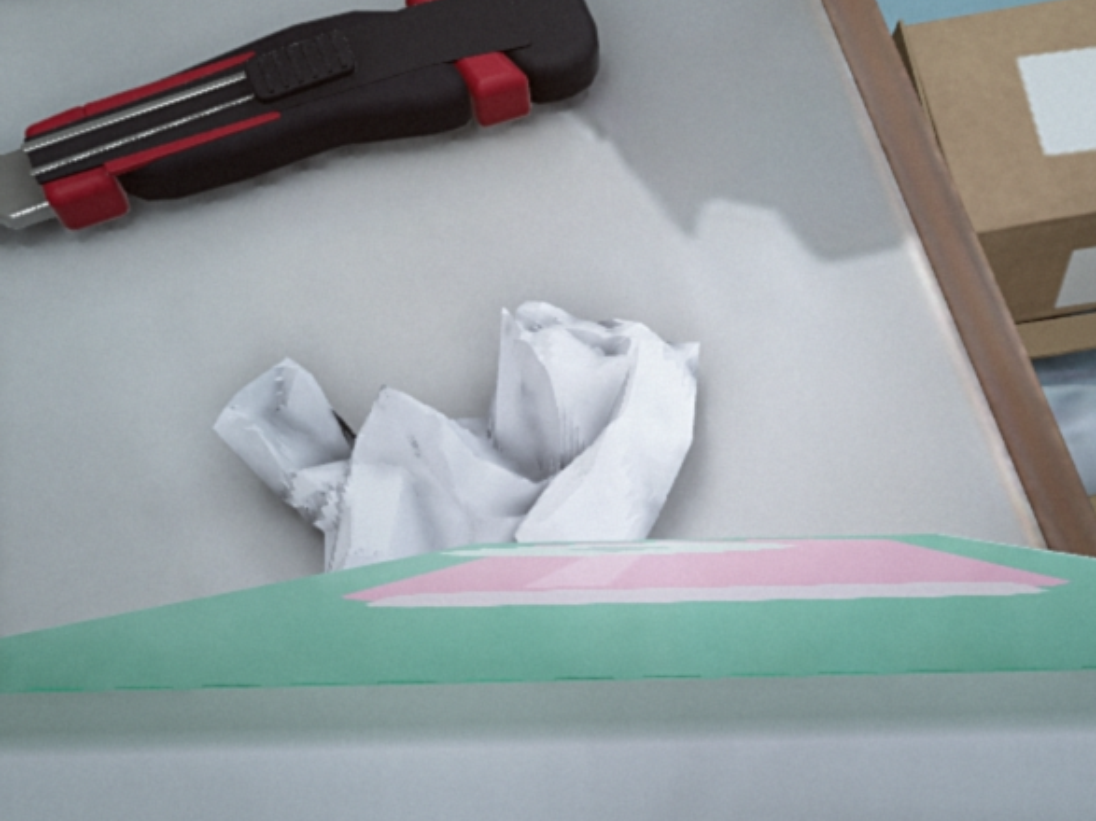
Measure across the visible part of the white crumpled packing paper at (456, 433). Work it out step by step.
Real size ~ 10.7 cm
Edge pixels: (239, 456), (694, 408)
Size in pixels = sqrt((694 - 239)**2 + (456 - 408)**2) = 458 px
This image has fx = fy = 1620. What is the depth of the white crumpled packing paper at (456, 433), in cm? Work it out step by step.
Distance = focal length * real size / size in pixels = 1620 * 10.7 / 458 = 37.8 cm
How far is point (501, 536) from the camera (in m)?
0.381
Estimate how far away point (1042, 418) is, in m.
0.416
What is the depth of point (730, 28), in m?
0.458
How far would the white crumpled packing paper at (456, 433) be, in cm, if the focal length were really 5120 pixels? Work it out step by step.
Distance = focal length * real size / size in pixels = 5120 * 10.7 / 458 = 119.6 cm
